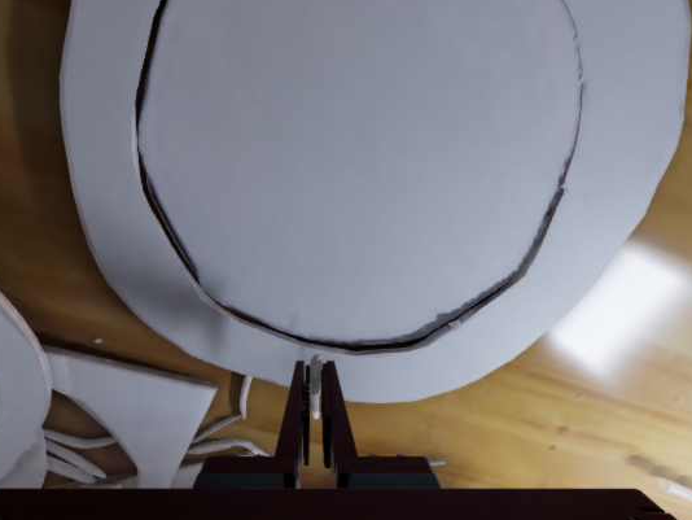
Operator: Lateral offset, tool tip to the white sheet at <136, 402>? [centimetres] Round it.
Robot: 11 left
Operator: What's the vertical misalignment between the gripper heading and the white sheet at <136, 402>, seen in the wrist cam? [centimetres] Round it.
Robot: 3 down
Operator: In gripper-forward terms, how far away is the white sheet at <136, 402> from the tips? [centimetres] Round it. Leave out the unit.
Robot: 4
